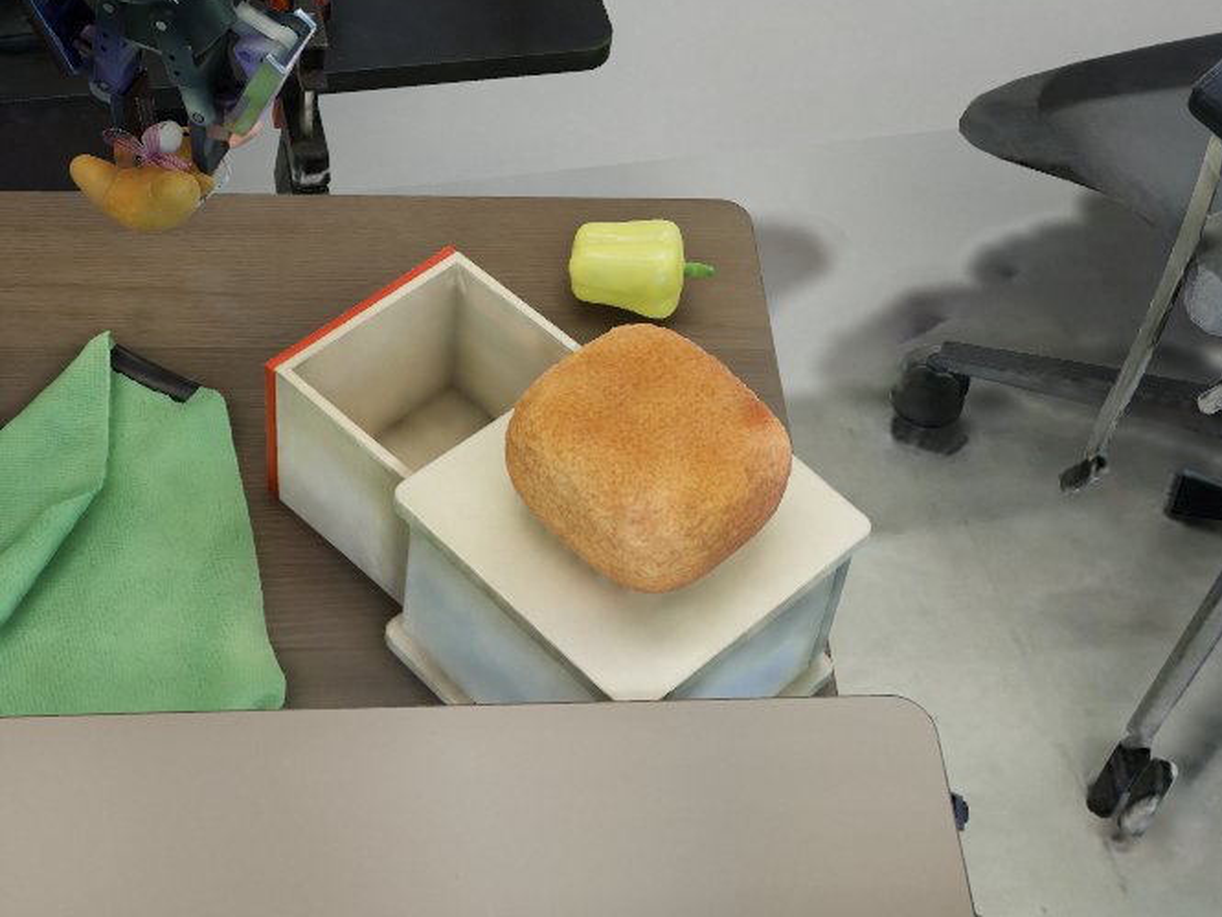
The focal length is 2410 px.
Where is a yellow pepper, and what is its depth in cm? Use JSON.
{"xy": [623, 278], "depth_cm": 122.6}
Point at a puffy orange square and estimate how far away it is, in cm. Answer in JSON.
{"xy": [618, 423], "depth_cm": 97.2}
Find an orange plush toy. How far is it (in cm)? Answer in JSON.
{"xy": [169, 192], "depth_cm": 105.8}
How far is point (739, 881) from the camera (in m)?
0.894
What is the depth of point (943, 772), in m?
0.938
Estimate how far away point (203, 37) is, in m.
1.025
